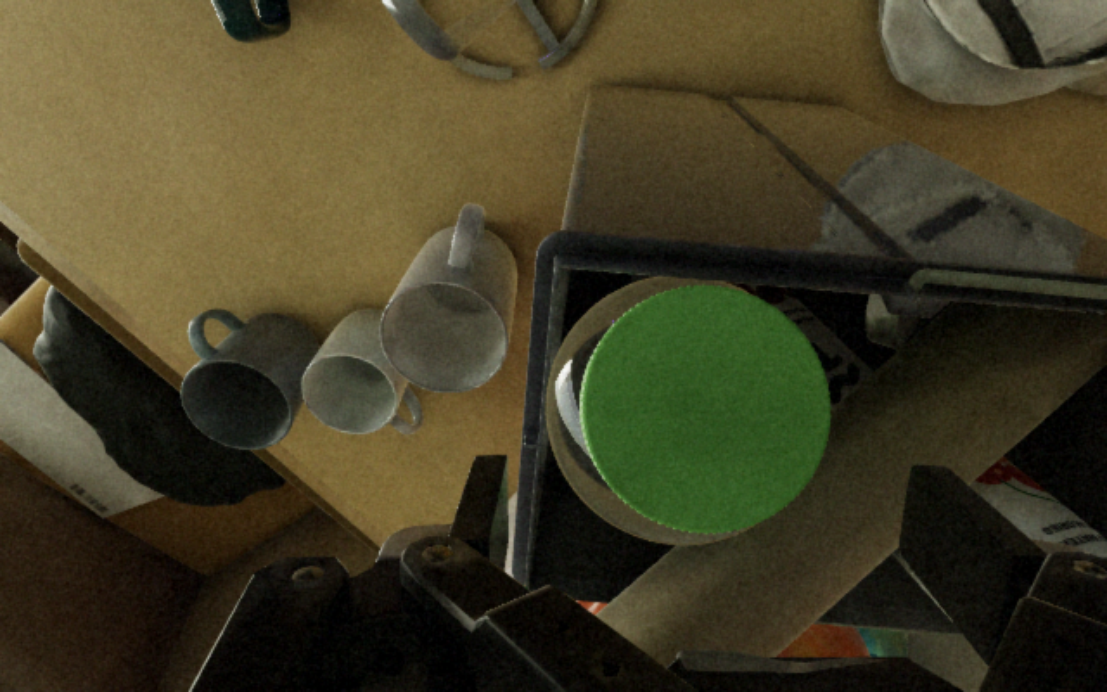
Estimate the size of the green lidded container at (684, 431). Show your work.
Real size ≈ 5.8 cm
Opposite edges: (579, 410), (829, 410)
Apparent size = 829 − 579 = 250 px
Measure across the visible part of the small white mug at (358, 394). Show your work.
Real size ≈ 8.9 cm
Opposite edges: (333, 330), (373, 432)
Apparent size = √((373 − 333)² + (432 − 330)²) = 110 px
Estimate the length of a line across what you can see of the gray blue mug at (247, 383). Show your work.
Real size ≈ 11.4 cm
Opposite edges: (239, 449), (257, 315)
Apparent size = √((257 − 239)² + (449 − 315)²) = 135 px
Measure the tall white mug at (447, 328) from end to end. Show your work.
Real size ≈ 13.2 cm
Opposite edges: (415, 383), (501, 240)
Apparent size = √((501 − 415)² + (383 − 240)²) = 167 px
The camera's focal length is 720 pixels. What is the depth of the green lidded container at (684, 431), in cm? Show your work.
Distance = focal length × real size ÷ apparent size = 720 × 5.8 ÷ 250 = 16.7 cm
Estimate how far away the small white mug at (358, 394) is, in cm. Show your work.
Distance = focal length × real size ÷ apparent size = 720 × 8.9 ÷ 110 = 58.3 cm
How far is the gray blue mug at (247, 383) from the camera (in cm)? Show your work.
Distance = focal length × real size ÷ apparent size = 720 × 11.4 ÷ 135 = 60.8 cm
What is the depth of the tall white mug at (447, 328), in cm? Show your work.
Distance = focal length × real size ÷ apparent size = 720 × 13.2 ÷ 167 = 56.9 cm
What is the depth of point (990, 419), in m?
0.238
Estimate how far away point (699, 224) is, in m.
0.245
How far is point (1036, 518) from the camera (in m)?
0.243
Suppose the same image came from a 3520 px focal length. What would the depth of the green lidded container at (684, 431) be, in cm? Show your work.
Distance = focal length × real size ÷ apparent size = 3520 × 5.8 ÷ 250 = 81.7 cm
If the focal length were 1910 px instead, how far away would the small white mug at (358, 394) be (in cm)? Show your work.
Distance = focal length × real size ÷ apparent size = 1910 × 8.9 ÷ 110 = 154.5 cm
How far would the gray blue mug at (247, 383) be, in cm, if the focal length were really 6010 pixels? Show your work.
Distance = focal length × real size ÷ apparent size = 6010 × 11.4 ÷ 135 = 507.5 cm
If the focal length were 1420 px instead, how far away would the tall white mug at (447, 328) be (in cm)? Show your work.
Distance = focal length × real size ÷ apparent size = 1420 × 13.2 ÷ 167 = 112.2 cm
